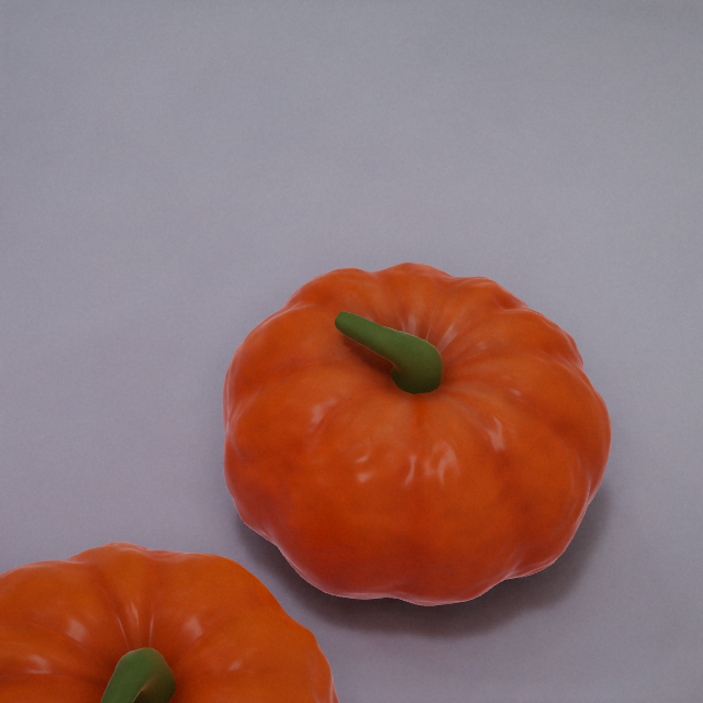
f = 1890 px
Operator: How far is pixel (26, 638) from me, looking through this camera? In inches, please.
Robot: It's roughly 13.5 inches from the lens.
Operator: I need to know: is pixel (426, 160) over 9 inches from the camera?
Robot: yes
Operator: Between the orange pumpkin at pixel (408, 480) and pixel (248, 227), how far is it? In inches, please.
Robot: 5.4 inches
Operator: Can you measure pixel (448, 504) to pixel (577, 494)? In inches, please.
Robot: Roughly 1.2 inches in a straight line.
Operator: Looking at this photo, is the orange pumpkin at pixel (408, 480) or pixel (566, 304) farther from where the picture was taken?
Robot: It's pixel (566, 304).
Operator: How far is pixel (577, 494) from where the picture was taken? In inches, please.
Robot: Pixel (577, 494) sits about 15.7 inches away.
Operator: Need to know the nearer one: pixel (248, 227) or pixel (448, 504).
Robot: That would be pixel (448, 504).
